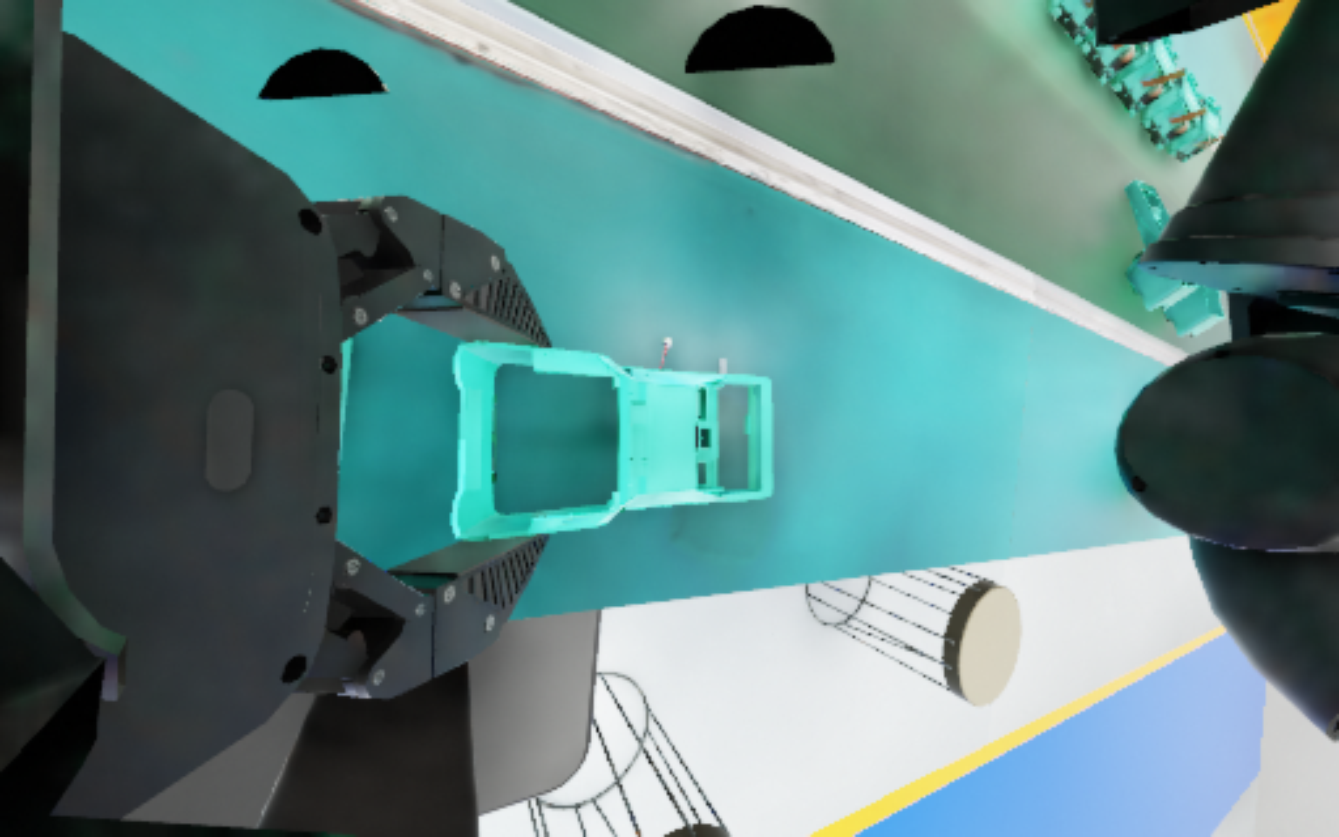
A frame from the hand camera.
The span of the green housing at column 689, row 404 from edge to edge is 7 cm.
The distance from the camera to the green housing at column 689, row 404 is 24 cm.
